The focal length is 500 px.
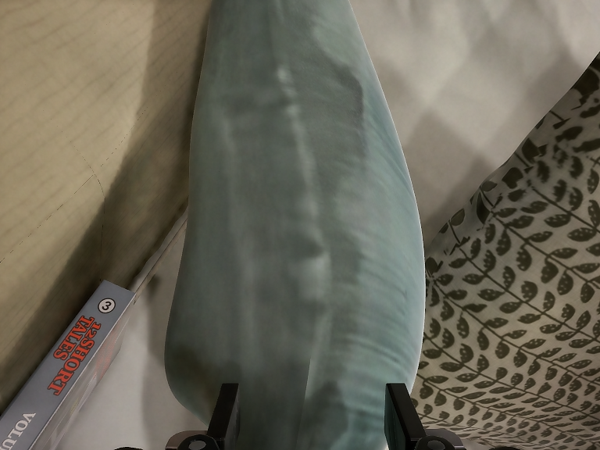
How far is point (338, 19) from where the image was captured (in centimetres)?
30.9

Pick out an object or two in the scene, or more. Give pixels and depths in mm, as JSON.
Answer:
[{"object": "gray rectangular box", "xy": [29, 412], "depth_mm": 288}]

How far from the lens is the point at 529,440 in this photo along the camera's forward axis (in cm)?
58.9

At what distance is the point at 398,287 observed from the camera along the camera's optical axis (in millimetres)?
252

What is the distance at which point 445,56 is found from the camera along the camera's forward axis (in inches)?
20.98

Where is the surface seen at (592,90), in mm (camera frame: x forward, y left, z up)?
(418, -245, 113)

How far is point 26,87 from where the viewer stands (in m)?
0.241

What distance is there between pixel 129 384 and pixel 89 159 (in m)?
0.234

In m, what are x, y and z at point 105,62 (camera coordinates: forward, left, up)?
(0.280, 0.109, 0.092)

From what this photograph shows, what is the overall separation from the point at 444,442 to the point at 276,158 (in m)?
0.150

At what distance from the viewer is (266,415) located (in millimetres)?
194

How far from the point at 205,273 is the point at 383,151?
0.126 meters

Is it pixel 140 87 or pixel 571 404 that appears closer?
pixel 140 87

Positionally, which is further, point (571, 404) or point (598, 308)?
point (571, 404)

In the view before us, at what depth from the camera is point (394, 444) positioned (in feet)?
0.572

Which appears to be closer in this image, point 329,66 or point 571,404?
point 329,66

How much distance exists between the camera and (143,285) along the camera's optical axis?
0.465 meters

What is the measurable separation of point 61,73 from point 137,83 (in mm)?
52
